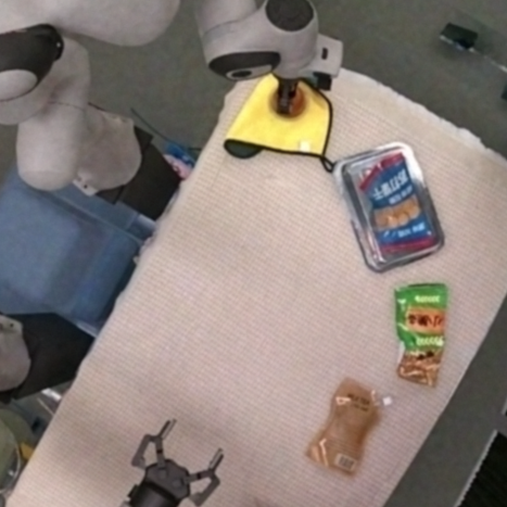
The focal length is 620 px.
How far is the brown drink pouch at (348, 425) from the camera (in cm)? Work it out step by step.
Real size ≈ 18.8 cm
Edges: (328, 468), (367, 386)
Apparent size = √((367 − 328)² + (468 − 386)²) = 91 px
Depth = focal length × real size ÷ apparent size = 620 × 18.8 ÷ 91 = 128.1 cm
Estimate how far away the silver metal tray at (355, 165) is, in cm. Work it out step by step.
Real size ≈ 24.6 cm
Edges: (368, 151), (410, 263)
Apparent size = √((410 − 368)² + (263 − 151)²) = 120 px
Depth = focal length × real size ÷ apparent size = 620 × 24.6 ÷ 120 = 127.1 cm
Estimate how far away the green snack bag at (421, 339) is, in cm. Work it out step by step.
Real size ≈ 20.6 cm
Edges: (421, 283), (421, 384)
Apparent size = 384 − 283 = 101 px
Depth = focal length × real size ÷ apparent size = 620 × 20.6 ÷ 101 = 126.5 cm
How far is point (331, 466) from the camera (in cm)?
121.9
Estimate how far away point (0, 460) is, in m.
1.873
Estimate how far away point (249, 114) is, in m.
1.251
